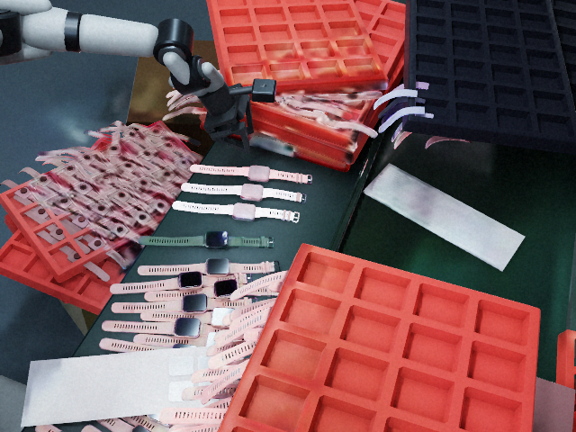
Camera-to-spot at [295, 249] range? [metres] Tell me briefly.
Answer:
Approximately 1.27 m.
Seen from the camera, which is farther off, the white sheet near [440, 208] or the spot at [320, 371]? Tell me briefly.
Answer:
The white sheet near [440, 208], by depth.
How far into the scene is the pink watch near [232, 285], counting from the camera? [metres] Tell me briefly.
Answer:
About 1.19 m from the camera.
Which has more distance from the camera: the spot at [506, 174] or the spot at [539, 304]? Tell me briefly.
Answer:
Looks like the spot at [506, 174].
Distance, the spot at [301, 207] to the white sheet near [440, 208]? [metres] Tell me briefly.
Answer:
The distance is about 0.28 m.
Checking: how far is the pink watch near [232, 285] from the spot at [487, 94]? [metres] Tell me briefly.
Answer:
Looks like 0.63 m.
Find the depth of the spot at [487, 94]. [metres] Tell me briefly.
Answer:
About 1.34 m.
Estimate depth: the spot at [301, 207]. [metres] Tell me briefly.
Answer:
1.34 m or so.
